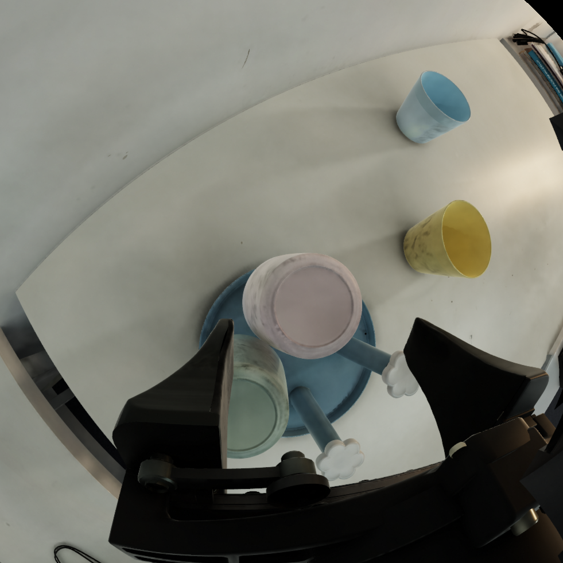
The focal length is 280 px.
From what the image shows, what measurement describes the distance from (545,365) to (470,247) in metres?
0.369

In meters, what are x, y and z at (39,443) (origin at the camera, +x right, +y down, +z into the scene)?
(-0.315, 0.212, 0.228)

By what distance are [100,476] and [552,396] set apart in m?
0.828

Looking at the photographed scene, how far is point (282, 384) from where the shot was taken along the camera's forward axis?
15.3 centimetres

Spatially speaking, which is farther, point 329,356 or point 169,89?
point 329,356

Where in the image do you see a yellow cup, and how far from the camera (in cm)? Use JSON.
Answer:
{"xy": [428, 241], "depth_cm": 24.7}

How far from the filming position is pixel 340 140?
0.304m

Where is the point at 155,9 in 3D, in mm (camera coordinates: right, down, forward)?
(-67, -168, 102)

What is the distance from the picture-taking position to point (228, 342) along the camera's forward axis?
93 millimetres

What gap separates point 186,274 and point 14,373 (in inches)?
11.11

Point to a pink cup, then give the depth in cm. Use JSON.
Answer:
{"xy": [298, 311], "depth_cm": 14.4}

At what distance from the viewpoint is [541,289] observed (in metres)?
0.360

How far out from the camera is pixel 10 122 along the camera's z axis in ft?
0.307

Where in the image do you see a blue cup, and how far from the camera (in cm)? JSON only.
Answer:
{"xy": [423, 105], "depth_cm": 25.0}

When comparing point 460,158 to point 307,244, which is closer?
point 307,244

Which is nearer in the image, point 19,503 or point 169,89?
point 169,89

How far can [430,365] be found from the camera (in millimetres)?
113

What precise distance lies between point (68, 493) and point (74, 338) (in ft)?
0.798

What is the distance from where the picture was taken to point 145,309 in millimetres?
261

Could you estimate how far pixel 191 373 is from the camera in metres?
0.070
